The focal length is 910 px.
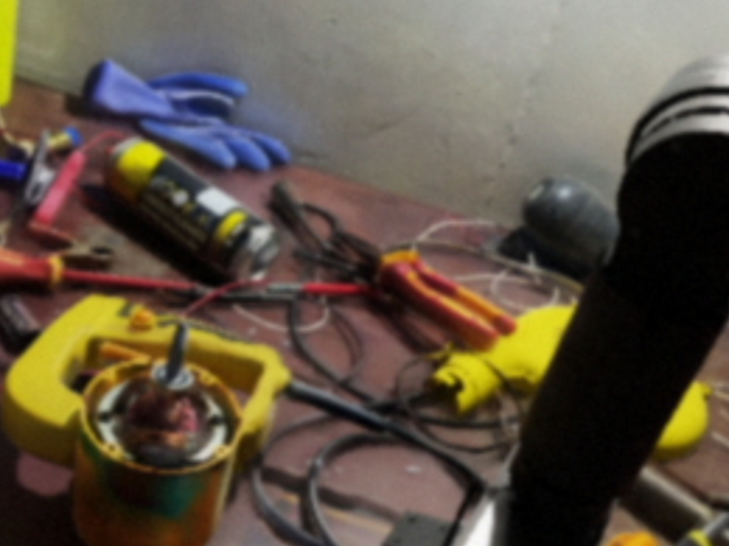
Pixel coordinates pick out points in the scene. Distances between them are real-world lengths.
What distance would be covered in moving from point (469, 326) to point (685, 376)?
0.357m

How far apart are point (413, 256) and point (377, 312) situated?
55 millimetres

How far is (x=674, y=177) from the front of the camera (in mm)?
305

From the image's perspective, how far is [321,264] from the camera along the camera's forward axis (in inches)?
29.71

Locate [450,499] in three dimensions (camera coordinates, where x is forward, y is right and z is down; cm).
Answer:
(59.5, 5.2, 14.1)

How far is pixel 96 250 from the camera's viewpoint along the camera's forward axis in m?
0.696

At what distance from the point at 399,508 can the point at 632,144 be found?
0.311 metres

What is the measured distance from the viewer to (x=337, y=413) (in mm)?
557

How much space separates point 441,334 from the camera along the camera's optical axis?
0.739m

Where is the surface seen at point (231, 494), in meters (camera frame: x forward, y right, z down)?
(0.550, -0.081, 0.130)

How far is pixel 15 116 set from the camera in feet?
2.804

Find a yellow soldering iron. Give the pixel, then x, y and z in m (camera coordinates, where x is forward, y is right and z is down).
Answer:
(719, 533), at (0.582, 0.212, 0.154)

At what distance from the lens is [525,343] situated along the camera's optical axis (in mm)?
712

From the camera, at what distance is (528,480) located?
0.377 metres
